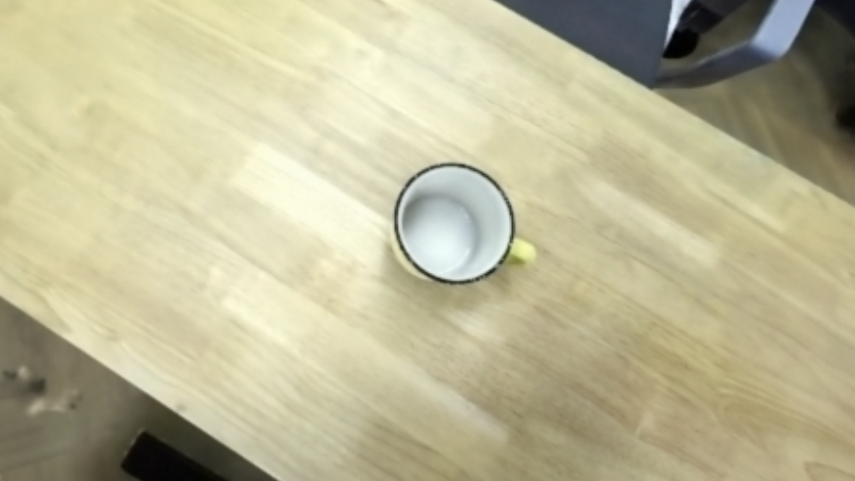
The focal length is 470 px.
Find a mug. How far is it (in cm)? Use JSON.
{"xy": [467, 232], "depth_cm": 44.1}
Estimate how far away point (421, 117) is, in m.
0.48
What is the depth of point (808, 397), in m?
0.44
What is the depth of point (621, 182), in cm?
47.6
